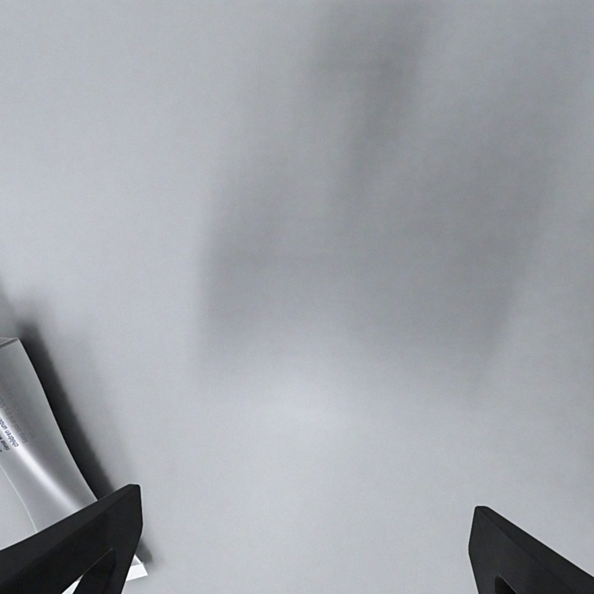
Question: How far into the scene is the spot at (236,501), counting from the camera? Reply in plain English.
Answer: The spot at (236,501) sits about 223 mm away.

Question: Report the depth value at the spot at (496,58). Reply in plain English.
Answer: The camera is 183 mm from the spot at (496,58).

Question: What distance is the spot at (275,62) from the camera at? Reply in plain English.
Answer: Roughly 192 mm from the viewpoint.

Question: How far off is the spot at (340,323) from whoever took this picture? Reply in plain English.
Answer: Depth: 205 mm.

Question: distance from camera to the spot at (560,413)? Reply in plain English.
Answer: About 201 mm.

